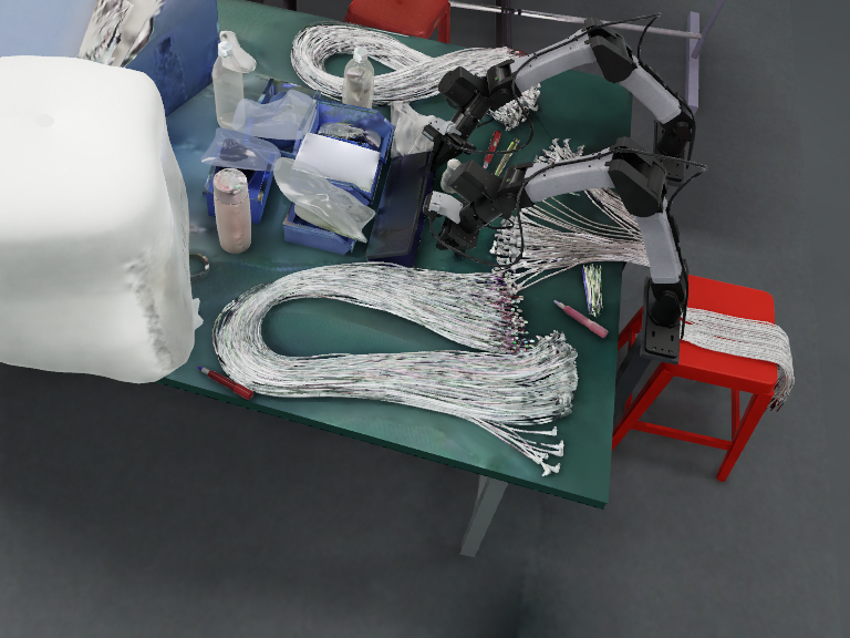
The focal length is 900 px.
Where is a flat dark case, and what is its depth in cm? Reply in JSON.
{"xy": [401, 233], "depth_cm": 192.4}
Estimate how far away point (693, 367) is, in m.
2.242
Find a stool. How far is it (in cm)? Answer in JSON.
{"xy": [692, 366], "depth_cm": 224.2}
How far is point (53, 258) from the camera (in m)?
1.432
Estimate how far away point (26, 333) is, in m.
1.544
